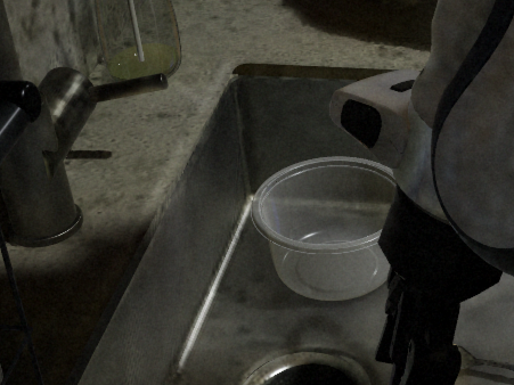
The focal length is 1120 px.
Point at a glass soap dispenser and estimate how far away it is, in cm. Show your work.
Location: (135, 24)
Edge pixels: (95, 13), (172, 0)
Span in the image = √((172 − 95)² + (13 − 0)²) = 78 px
True span ≈ 6.6 cm
Distance = focal length × true span ÷ span in the image = 1120 × 6.6 ÷ 78 = 94.8 cm
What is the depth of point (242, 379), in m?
0.913
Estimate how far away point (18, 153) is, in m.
0.766
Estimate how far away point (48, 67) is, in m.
0.932
